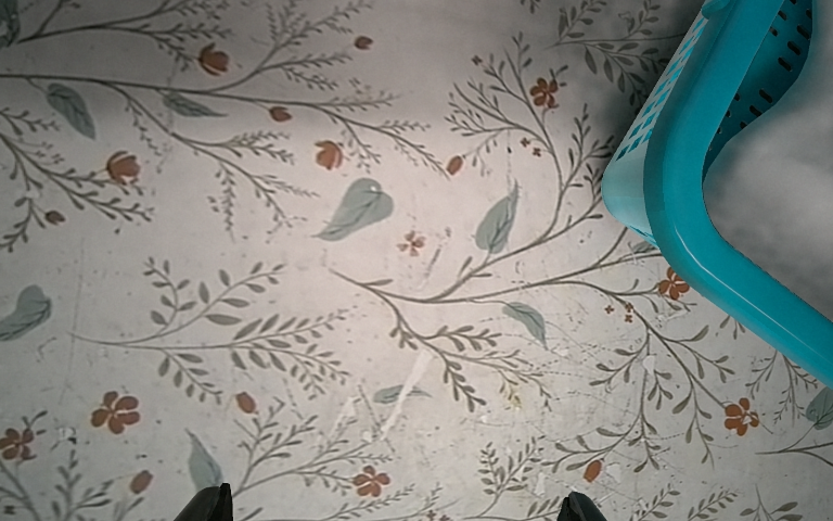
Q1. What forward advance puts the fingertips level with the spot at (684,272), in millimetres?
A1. 74

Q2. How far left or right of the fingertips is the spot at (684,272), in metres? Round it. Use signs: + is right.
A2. 0.08

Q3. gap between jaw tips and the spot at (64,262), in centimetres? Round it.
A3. 19

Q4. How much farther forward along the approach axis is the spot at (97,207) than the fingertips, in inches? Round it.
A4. 6

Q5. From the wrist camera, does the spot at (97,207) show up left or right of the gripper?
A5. left

